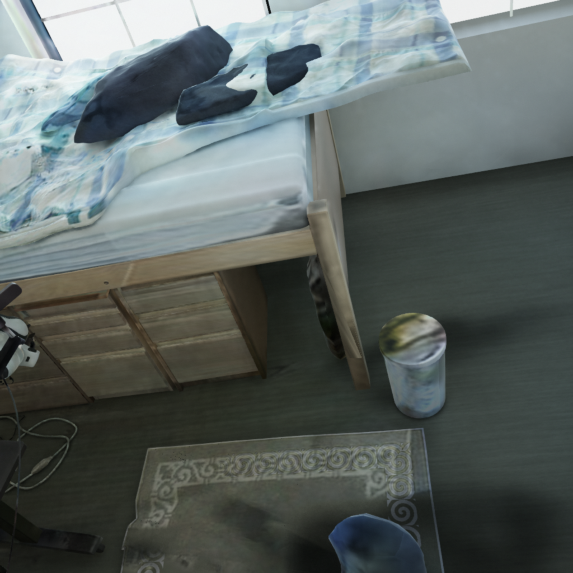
Q: I want to know how far the point at column 178, row 487 is from the camera.
A: It's 2.44 m away.
Q: nearer the camera? the point at column 346, row 409 or the point at column 12, row 155
A: The point at column 12, row 155 is closer to the camera.
Q: I want to know how far the round bin seen at column 424, row 347 is from the camera.
A: Roughly 2.16 m from the viewpoint.
Q: Tell me how far into the scene the point at column 127, row 464 sits, measured from the camera.
A: 2.58 m, roughly.
Q: Estimate depth: the point at column 503, row 356.
A: Looks like 2.52 m.
Q: quick q: the point at column 413, row 10 farther from cam than the point at column 157, row 250? Write 1 for yes and 0 for no.
A: 1
